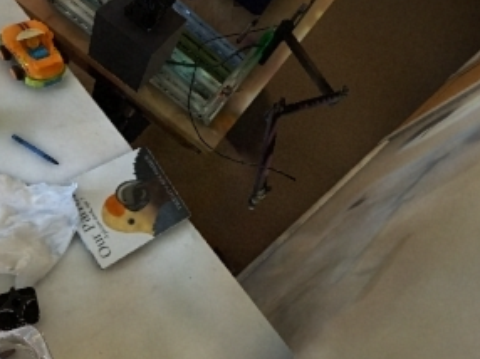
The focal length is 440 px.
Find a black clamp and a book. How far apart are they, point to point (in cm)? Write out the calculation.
Black clamp: pixel (12, 304), depth: about 57.0 cm
Book: pixel (106, 202), depth: about 77.1 cm
Gap across the image: about 12.6 cm
Depth gap = 77.1 - 57.0 = 20.1 cm
Total distance = sqrt(gap across the image^2 + depth gap^2) = sqrt(12.6^2 + 20.1^2) = 23.7 cm
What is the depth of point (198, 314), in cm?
78.5
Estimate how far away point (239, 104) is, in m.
1.240
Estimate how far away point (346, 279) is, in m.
1.017
